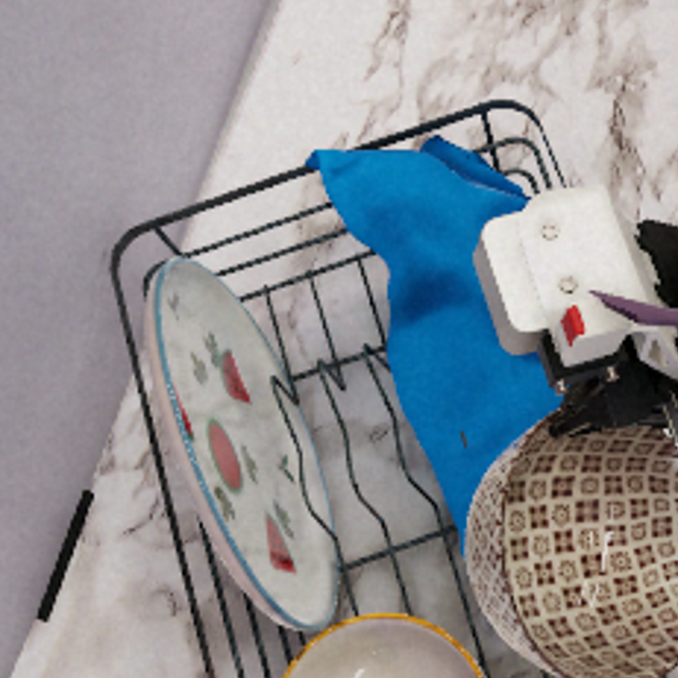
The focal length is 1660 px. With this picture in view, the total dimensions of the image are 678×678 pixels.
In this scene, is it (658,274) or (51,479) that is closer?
(658,274)

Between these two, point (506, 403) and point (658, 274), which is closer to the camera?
point (658, 274)

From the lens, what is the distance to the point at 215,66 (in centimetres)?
103.8

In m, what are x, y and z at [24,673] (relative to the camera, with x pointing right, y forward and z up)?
(-0.179, 0.949, -0.191)

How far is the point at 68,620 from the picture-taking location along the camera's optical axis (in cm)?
95.8

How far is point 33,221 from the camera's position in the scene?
2.762 feet

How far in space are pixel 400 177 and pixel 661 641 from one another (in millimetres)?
289

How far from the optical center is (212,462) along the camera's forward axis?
2.770 feet

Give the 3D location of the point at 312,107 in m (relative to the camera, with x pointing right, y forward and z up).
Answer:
(-0.017, 1.071, 0.150)

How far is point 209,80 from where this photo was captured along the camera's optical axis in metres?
1.034

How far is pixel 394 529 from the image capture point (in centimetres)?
95.4

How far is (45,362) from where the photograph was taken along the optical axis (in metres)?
0.893

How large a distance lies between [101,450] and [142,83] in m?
0.221

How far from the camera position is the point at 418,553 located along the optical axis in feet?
3.107

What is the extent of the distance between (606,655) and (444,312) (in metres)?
0.233

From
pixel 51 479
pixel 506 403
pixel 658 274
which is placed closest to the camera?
pixel 658 274

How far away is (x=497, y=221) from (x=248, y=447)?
38.8 centimetres

